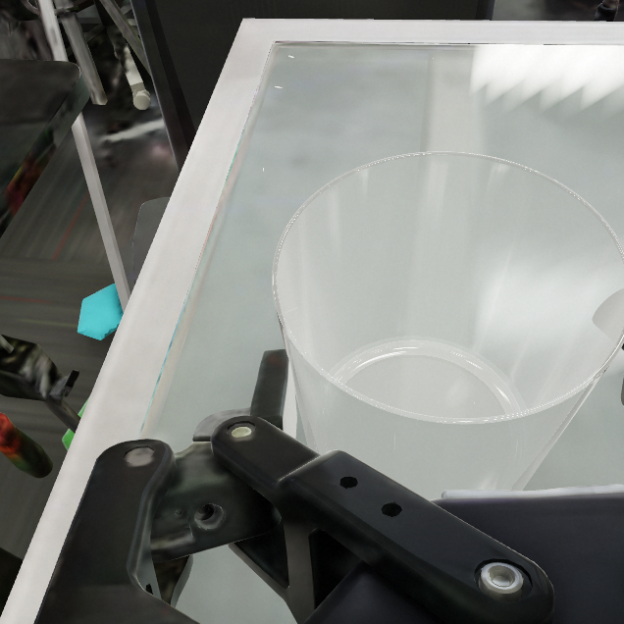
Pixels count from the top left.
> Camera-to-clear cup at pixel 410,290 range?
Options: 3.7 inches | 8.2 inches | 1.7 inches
8.2 inches
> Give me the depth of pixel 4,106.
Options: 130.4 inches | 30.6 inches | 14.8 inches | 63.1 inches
14.8 inches
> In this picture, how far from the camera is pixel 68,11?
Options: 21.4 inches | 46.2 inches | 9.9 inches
46.2 inches
